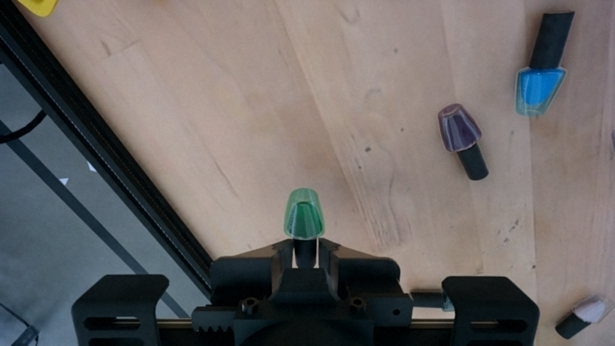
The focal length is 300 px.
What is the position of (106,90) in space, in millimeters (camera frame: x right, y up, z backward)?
(-149, 61, -219)

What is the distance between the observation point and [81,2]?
0.190m

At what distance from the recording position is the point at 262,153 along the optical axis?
0.786ft

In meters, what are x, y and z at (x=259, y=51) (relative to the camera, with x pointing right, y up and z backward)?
(-0.032, 0.082, -0.200)

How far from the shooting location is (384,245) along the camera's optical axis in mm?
284

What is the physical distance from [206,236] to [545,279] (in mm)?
342

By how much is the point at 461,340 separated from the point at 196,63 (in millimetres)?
217

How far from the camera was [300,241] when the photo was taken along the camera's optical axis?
0.185 meters

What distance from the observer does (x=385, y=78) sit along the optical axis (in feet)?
0.674

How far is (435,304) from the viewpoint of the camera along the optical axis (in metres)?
0.300

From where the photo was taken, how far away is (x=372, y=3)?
0.600 feet

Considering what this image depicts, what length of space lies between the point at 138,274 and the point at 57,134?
1.425 meters

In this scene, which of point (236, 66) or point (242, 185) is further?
point (242, 185)

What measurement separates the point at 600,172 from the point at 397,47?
19.6cm

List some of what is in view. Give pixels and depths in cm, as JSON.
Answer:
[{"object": "bright blue nail polish", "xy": [529, 95], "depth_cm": 19.2}, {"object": "dark purple nail polish", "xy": [456, 116], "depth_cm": 19.9}, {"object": "green nail polish", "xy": [310, 221], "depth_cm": 17.4}, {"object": "pale lavender nail polish", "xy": [587, 307], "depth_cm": 29.9}]

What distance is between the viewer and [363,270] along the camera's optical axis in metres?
0.136

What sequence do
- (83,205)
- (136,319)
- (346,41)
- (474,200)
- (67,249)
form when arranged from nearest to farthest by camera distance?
(136,319) → (346,41) → (474,200) → (83,205) → (67,249)

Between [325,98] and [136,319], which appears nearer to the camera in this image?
[136,319]
